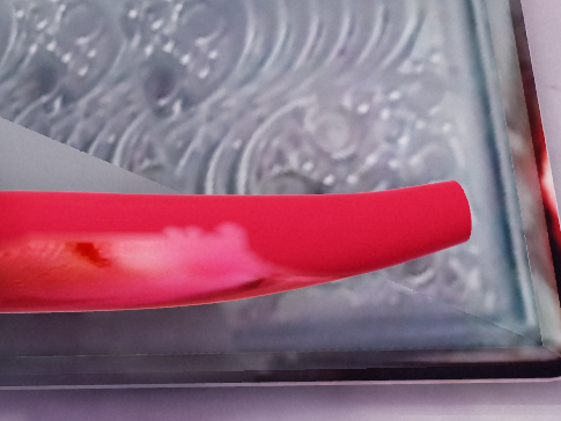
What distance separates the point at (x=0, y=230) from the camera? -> 13.3 centimetres
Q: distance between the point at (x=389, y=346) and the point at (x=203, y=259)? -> 8.2 centimetres
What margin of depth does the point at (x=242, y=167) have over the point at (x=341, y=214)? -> 4.0 centimetres
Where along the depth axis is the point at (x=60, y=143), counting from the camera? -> 18.4 centimetres
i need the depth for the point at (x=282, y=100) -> 19.2 centimetres
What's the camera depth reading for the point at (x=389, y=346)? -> 18.8 centimetres
